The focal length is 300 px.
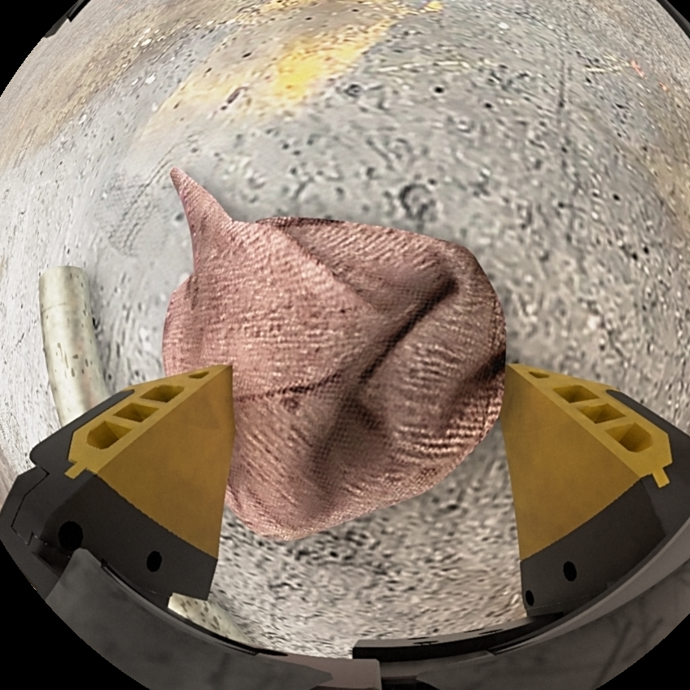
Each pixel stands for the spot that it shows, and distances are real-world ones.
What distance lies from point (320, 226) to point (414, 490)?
3.54 inches

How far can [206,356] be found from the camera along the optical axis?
10.3cm

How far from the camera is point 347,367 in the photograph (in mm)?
79

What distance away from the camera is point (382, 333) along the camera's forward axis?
0.077 metres

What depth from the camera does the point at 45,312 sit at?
10.0 centimetres

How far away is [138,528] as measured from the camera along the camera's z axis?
46 mm

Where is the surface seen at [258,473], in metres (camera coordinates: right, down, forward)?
(-0.032, 0.046, 0.098)

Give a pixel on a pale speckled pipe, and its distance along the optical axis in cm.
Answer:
(64, 364), 10.3 cm

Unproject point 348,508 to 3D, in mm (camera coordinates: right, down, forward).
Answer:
(0, 57, 95)

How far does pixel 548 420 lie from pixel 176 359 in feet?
0.445

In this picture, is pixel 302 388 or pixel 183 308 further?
pixel 183 308

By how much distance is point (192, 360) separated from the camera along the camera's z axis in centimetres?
10.9

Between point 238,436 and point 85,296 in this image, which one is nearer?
point 238,436

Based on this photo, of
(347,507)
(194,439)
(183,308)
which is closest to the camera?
(194,439)

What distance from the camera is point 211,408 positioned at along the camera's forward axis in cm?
8.2

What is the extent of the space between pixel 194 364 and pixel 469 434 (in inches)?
3.95

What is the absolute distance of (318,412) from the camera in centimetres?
8.3

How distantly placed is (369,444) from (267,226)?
7.4 centimetres

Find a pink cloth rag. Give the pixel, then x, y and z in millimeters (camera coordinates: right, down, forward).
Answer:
(347, 316), at (1, -8, 83)
